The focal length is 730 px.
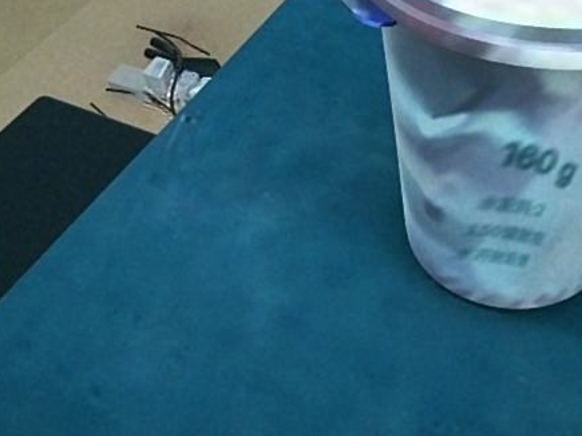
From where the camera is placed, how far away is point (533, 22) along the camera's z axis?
4.24 inches

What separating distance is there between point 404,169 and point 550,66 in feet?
0.21

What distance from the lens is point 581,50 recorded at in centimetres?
10.7

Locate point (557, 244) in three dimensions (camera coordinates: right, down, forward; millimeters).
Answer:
(58, 6, 158)

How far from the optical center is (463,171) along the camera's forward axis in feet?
0.48

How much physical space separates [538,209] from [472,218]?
15 millimetres

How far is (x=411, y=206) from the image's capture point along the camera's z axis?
0.585ft

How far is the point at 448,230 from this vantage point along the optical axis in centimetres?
16.7

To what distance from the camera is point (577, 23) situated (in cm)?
10.6

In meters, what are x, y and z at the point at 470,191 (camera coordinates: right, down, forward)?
(0.037, -0.005, 0.151)

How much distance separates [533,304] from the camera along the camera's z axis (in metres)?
0.18

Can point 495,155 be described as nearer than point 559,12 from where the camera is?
No

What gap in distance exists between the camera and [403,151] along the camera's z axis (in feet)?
0.54

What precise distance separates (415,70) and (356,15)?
0.059 ft

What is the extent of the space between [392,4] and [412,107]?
0.098 ft

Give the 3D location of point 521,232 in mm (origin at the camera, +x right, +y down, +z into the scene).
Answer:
(49, 3, 155)

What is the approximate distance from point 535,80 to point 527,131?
0.01 metres

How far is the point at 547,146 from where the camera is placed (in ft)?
0.43
